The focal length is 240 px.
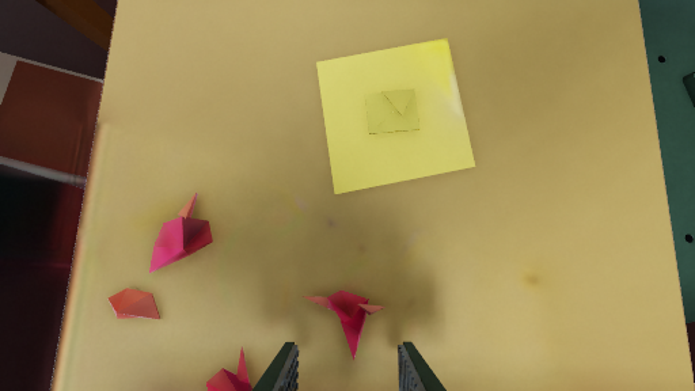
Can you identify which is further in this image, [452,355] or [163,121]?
[163,121]

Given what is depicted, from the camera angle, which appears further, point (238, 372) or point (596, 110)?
point (596, 110)

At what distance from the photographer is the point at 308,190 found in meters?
0.170

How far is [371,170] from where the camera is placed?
0.557 ft

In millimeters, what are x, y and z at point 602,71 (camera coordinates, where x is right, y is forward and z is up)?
(189, 181, 92)

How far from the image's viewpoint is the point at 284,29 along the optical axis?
186mm

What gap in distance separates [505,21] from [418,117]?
0.106 meters

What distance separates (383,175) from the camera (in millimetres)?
169

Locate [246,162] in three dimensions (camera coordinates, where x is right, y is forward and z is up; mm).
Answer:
(-72, 173, 24)

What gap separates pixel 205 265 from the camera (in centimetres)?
16.3

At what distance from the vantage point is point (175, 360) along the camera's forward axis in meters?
0.156

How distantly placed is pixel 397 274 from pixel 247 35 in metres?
0.207

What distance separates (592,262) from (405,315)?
13.1cm

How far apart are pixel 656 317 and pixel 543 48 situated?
0.653ft

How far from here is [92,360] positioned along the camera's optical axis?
15.6 centimetres

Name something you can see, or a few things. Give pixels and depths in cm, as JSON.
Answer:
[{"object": "small yellow folded paper", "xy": [392, 109], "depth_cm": 17.3}, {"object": "yellow paper square", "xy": [435, 94], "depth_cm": 17.7}]

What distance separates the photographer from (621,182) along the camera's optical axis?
0.558 feet
